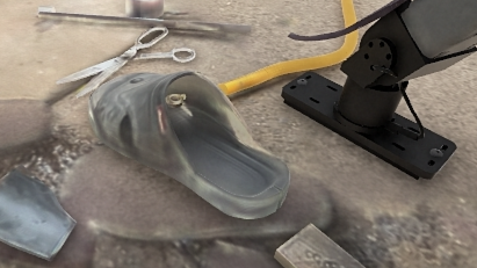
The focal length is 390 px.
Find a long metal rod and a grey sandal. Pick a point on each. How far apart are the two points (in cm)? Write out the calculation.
Long metal rod: pixel (95, 19), depth ~ 67.9 cm
Grey sandal: pixel (210, 164), depth ~ 39.0 cm
Gap in the image plane ~ 28.6 cm
Depth gap = 67.9 - 39.0 = 28.9 cm
Distance = sqrt(gap in the image plane**2 + depth gap**2) = sqrt(28.6**2 + 28.9**2) = 40.7 cm
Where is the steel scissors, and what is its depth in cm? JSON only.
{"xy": [109, 69], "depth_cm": 56.8}
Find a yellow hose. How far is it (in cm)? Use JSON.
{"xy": [277, 69], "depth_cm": 55.3}
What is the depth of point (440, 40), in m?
0.330
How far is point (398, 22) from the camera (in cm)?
35.8
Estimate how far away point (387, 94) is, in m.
0.417
